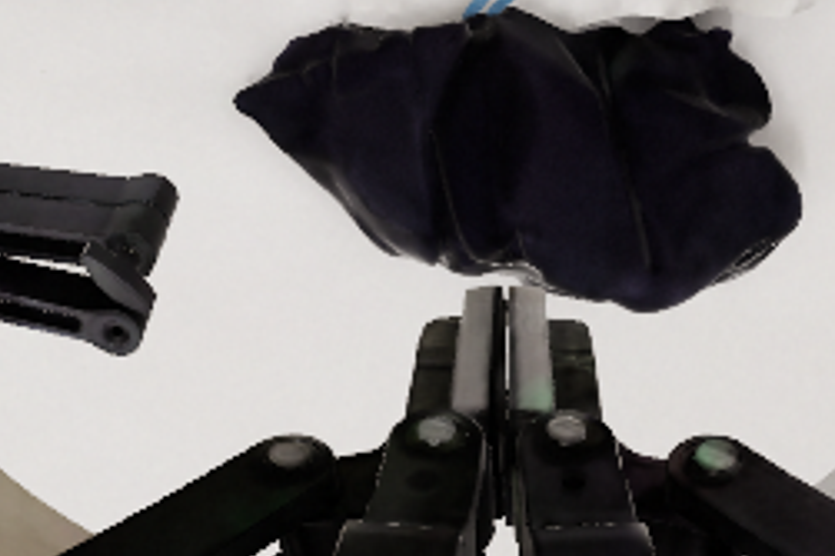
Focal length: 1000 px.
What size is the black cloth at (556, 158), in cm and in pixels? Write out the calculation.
Real size ≈ 31.1 cm
Opposite edges: (272, 142), (788, 172)
Apparent size = √((788 − 272)² + (172 − 142)²) = 517 px
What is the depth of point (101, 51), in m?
0.587
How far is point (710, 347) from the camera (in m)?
0.740
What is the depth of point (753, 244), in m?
0.584
